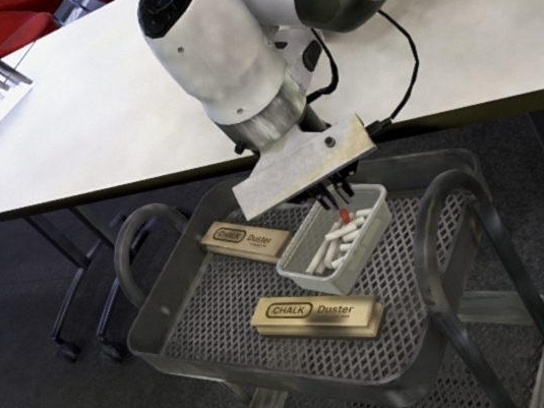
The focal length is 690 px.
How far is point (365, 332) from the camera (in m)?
0.706
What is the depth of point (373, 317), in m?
0.709
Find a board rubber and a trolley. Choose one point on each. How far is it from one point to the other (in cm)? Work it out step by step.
Board rubber: at (337, 309), depth ≈ 72.9 cm
Trolley: at (390, 388), depth ≈ 61.9 cm
Gap across the image ≈ 6.7 cm
Depth gap = 72.9 − 61.9 = 11.0 cm
Total distance = √(gap across the image² + depth gap²) = √(6.7² + 11.0²) = 12.9 cm
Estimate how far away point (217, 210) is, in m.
1.000
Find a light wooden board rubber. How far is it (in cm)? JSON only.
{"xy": [239, 235], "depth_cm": 91.7}
